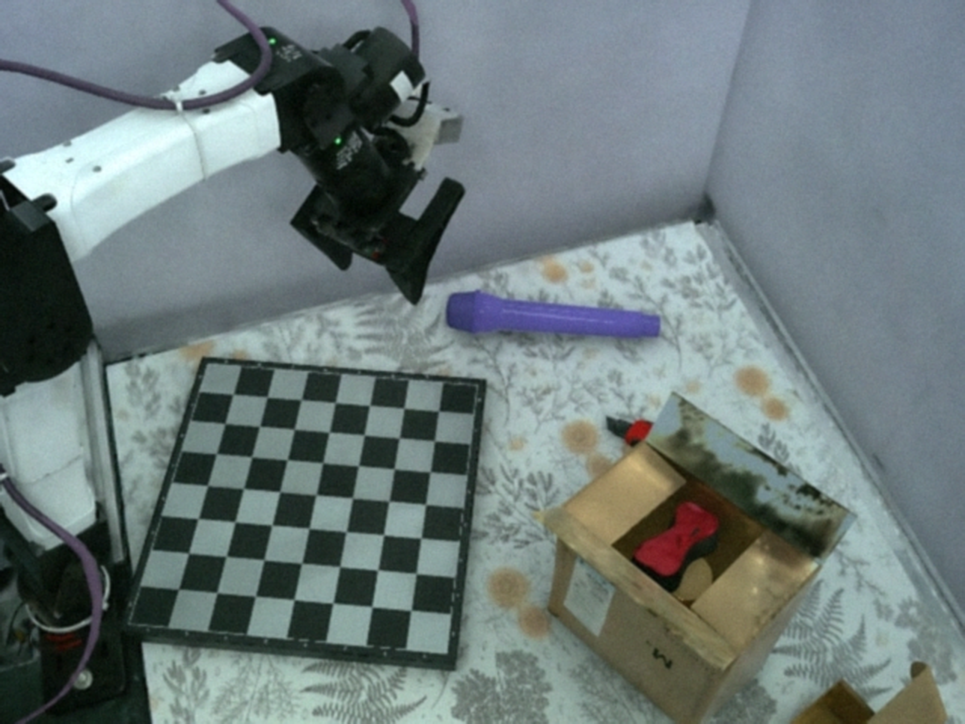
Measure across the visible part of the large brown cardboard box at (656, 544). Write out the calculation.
True size ≈ 19.0 cm
Edges: (579, 491), (784, 631)
Size in the image = sqrt((784 - 579)^2 + (631 - 491)^2) = 248 px
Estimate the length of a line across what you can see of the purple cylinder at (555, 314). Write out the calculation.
True size ≈ 23.6 cm
Edges: (445, 311), (660, 317)
Size in the image = sqrt((660 - 445)^2 + (317 - 311)^2) = 215 px
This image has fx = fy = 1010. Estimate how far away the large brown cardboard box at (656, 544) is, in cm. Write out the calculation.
Distance from the camera = focal length * true size / size in the image = 1010 * 19.0 / 248 = 77.4 cm
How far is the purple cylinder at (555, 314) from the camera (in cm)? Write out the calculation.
Distance from the camera = focal length * true size / size in the image = 1010 * 23.6 / 215 = 110.9 cm
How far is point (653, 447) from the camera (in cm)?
79.5
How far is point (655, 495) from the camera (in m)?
0.77
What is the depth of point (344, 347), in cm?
111.6
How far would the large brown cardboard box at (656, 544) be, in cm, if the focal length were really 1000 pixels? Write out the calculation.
Distance from the camera = focal length * true size / size in the image = 1000 * 19.0 / 248 = 76.6 cm
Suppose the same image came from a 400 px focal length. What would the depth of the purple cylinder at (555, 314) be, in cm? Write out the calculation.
Distance from the camera = focal length * true size / size in the image = 400 * 23.6 / 215 = 43.9 cm
